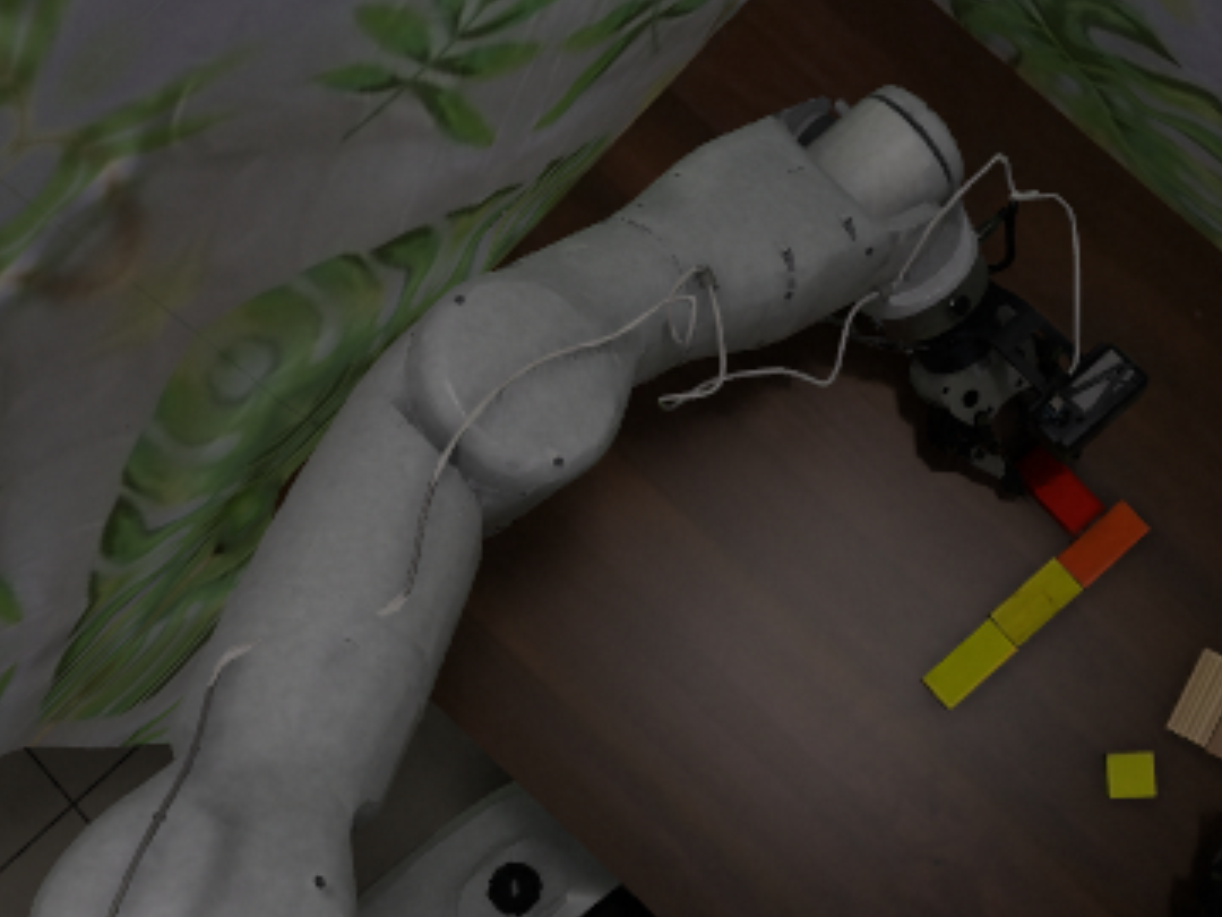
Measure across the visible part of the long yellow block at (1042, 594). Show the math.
Actual span ≈ 6.0 cm
Edge pixels: (1001, 631), (1068, 572)
Apparent span = √((1068 − 1001)² + (631 − 572)²) = 89 px
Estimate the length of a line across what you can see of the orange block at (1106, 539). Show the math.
Actual span ≈ 6.1 cm
Edge pixels: (1069, 573), (1136, 513)
Apparent span = √((1136 − 1069)² + (573 − 513)²) = 90 px
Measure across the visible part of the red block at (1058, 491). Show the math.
Actual span ≈ 6.0 cm
Edge pixels: (1025, 458), (1089, 522)
Apparent span = √((1089 − 1025)² + (522 − 458)²) = 91 px
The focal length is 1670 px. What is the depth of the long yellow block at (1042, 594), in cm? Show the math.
Depth = focal length × actual span ÷ apparent span = 1670 × 6.0 ÷ 89 = 112.6 cm
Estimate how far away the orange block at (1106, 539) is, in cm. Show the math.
Depth = focal length × actual span ÷ apparent span = 1670 × 6.1 ÷ 90 = 113.2 cm
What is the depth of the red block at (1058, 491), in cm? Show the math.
Depth = focal length × actual span ÷ apparent span = 1670 × 6.0 ÷ 91 = 110.1 cm
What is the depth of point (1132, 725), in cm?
112.0
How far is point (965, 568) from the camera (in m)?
1.137
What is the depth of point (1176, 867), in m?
1.109
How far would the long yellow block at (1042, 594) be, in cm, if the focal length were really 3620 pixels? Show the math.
Depth = focal length × actual span ÷ apparent span = 3620 × 6.0 ÷ 89 = 244.0 cm
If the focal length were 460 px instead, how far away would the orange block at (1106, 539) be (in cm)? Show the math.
Depth = focal length × actual span ÷ apparent span = 460 × 6.1 ÷ 90 = 31.2 cm
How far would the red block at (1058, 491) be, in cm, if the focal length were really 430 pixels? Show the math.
Depth = focal length × actual span ÷ apparent span = 430 × 6.0 ÷ 91 = 28.4 cm
